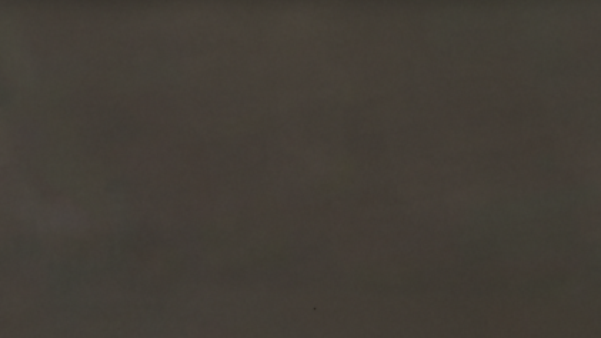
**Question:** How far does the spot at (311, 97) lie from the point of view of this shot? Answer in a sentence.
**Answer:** It's 103.6 cm away.

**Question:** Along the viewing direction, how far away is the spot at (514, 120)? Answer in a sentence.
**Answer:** The spot at (514, 120) sits about 103.1 cm away.

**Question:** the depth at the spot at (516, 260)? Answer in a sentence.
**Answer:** The camera is 101.4 cm from the spot at (516, 260).

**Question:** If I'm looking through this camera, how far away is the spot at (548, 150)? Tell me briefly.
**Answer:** Somewhere near 102.7 cm.

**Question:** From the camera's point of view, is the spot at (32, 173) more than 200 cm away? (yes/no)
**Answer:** no

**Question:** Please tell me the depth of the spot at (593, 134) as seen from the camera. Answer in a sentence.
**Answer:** Its depth is about 102.9 cm.

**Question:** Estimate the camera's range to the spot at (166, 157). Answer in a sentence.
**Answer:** Its depth is about 103.0 cm.

